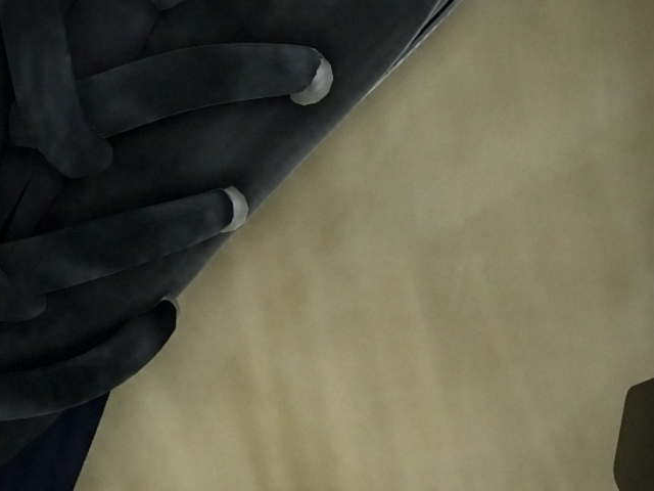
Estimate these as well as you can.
[request] How far is pixel column 448, row 433 located from pixel column 200, row 390?
A: 5.2 centimetres
B: 8.3 centimetres
[reply] A
[request] How far away from the viewer does pixel column 471, row 273 sit?
A: 15.1 centimetres
B: 10.4 centimetres
[reply] A
[request] Distance between pixel column 322, row 233 and pixel column 536, row 235 please
A: 2.3 centimetres
B: 4.0 centimetres
[reply] B
[request] Next, the distance between pixel column 471, row 273 and pixel column 360, row 264.
[reply] 2.1 centimetres
[request] what depth is pixel column 200, row 390 at
A: 15.9 centimetres
B: 10.2 centimetres
[reply] A
